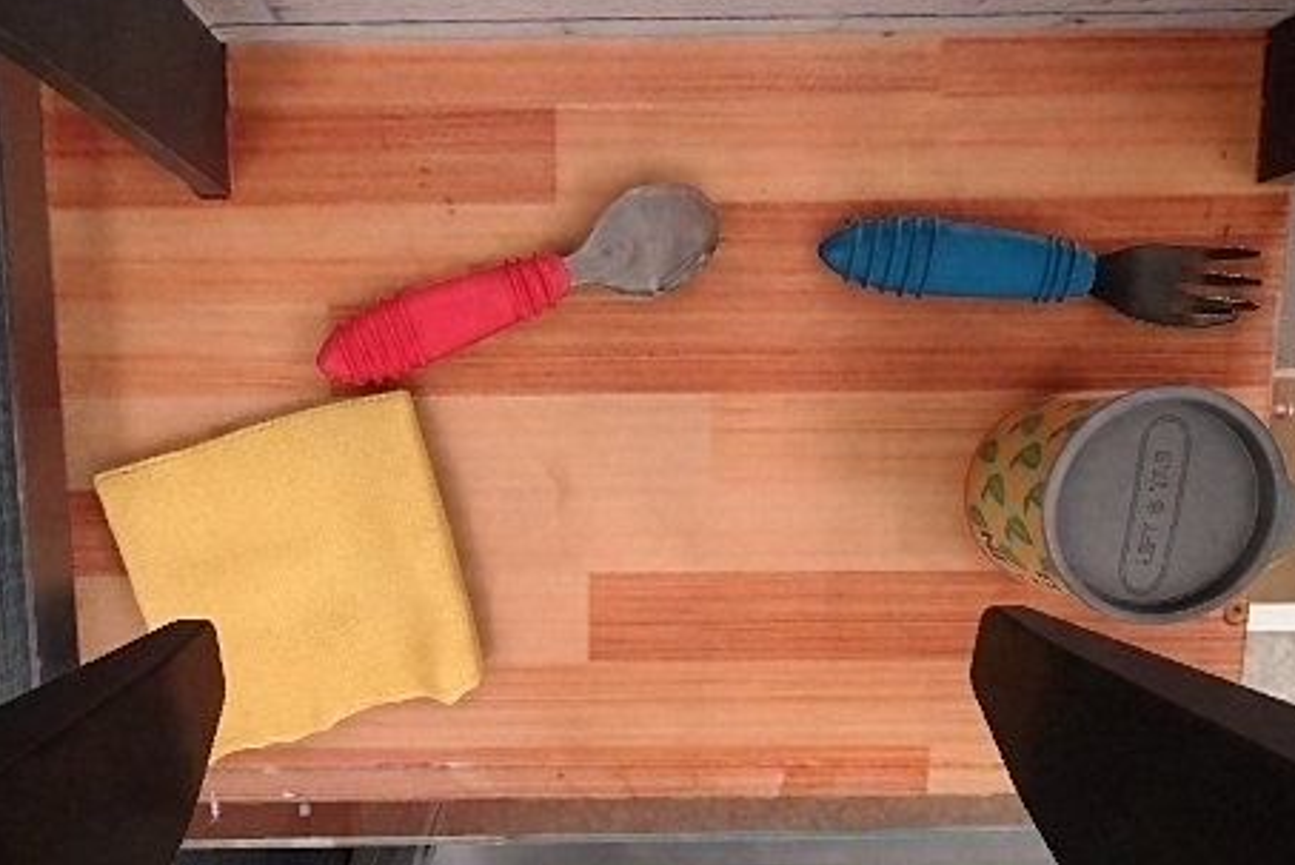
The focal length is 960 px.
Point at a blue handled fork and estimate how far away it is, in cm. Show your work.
Pixel: (979, 255)
Edges: (818, 247), (1184, 285)
Span in the image = sqrt((1184 - 818)**2 + (285 - 247)**2) = 368 px
True span ~ 11.9 cm
Depth = focal length * true span / span in the image = 960 * 11.9 / 368 = 31.0 cm
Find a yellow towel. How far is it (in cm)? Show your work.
Pixel: (340, 492)
Edges: (148, 625), (450, 534)
Span in the image = sqrt((450 - 148)**2 + (625 - 534)**2) = 315 px
True span ~ 10.7 cm
Depth = focal length * true span / span in the image = 960 * 10.7 / 315 = 32.6 cm
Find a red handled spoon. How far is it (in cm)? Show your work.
Pixel: (449, 315)
Edges: (331, 379), (715, 212)
Span in the image = sqrt((715 - 331)**2 + (379 - 212)**2) = 419 px
True span ~ 13.2 cm
Depth = focal length * true span / span in the image = 960 * 13.2 / 419 = 30.2 cm
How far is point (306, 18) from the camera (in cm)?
28.6
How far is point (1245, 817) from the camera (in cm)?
7.3
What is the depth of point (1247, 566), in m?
0.266
